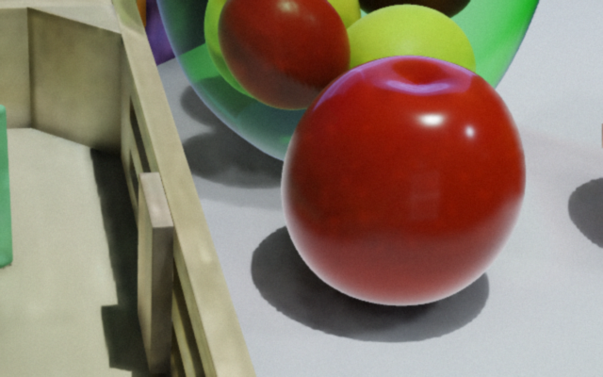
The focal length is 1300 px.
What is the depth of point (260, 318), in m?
0.40
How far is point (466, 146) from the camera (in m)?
0.37
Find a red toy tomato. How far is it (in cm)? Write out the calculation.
Location: (415, 222)
Opposite edges: (403, 55), (403, 305)
Size in the image = 305 - 55 = 250 px
Actual size ≈ 7.6 cm
Distance = focal length · actual size / size in the image = 1300 · 7.6 / 250 = 39.5 cm
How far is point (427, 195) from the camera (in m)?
0.37
